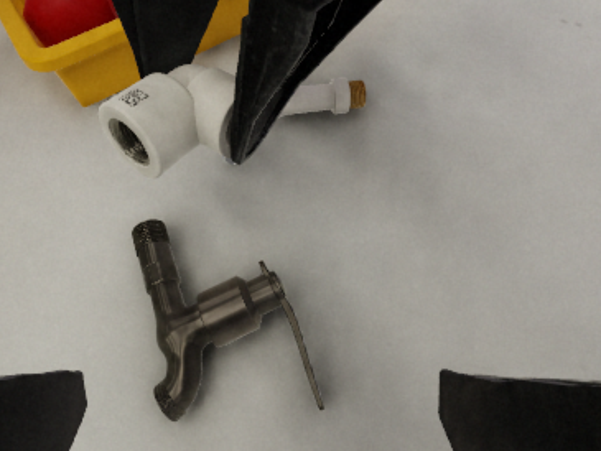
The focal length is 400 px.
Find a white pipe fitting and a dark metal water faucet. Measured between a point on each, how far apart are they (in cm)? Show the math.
White pipe fitting: at (180, 112), depth ≈ 16.1 cm
Dark metal water faucet: at (241, 306), depth ≈ 19.9 cm
Difference across the image ≈ 9.3 cm
Depth difference = 19.9 − 16.1 = 3.8 cm
Straight-line distance = √(difference across the image² + depth difference²) = √(9.3² + 3.8²) = 10.0 cm
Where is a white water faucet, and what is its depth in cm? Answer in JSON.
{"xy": [341, 88], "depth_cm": 28.9}
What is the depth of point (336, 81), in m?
0.292
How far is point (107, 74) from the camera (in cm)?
31.8
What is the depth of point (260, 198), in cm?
27.1
